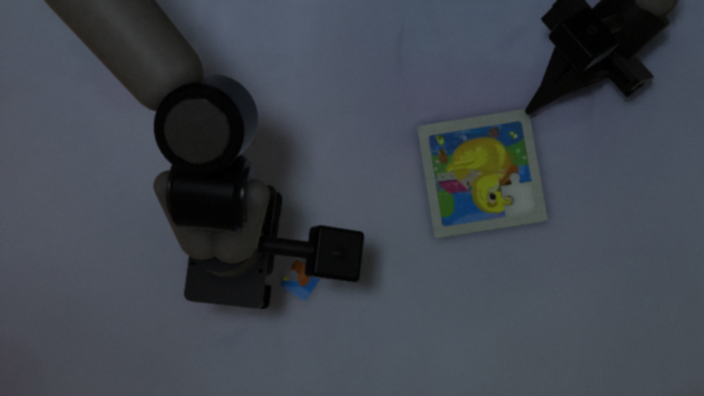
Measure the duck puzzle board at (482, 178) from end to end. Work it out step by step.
Physical size ~ 10.9 cm
Edges: (473, 117), (491, 230)
Size in the image = sqrt((491 - 473)**2 + (230 - 117)**2) = 114 px
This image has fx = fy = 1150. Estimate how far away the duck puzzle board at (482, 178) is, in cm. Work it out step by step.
Distance from the camera = focal length * physical size / size in the image = 1150 * 10.9 / 114 = 110.0 cm
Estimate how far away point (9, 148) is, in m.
1.14
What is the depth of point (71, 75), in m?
1.14
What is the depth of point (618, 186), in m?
1.08
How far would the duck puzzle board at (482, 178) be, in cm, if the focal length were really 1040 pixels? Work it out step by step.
Distance from the camera = focal length * physical size / size in the image = 1040 * 10.9 / 114 = 99.4 cm
